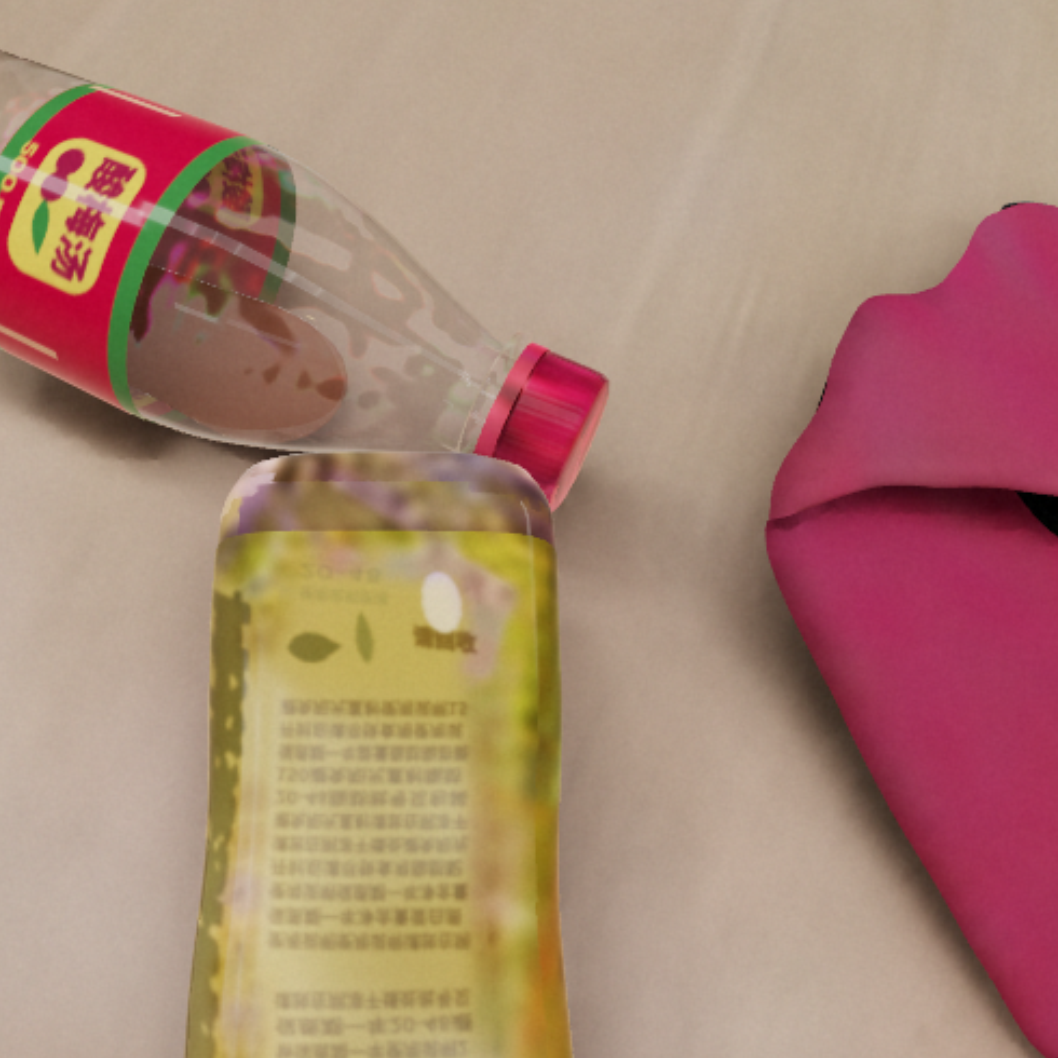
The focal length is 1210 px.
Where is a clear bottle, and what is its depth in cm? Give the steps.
Position in the image: (31, 251)
Endpoints: (34, 365), (164, 106)
Size in pixels = √((164 − 34)² + (365 − 106)²) = 290 px
Physical size ≈ 6.0 cm
Distance from the camera = focal length × physical size / size in pixels = 1210 × 6.0 / 290 = 25.0 cm
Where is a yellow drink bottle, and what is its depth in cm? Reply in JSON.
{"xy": [381, 804], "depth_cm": 17.3}
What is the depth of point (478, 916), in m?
0.165
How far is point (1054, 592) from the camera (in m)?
0.226
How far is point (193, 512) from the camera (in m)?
0.261
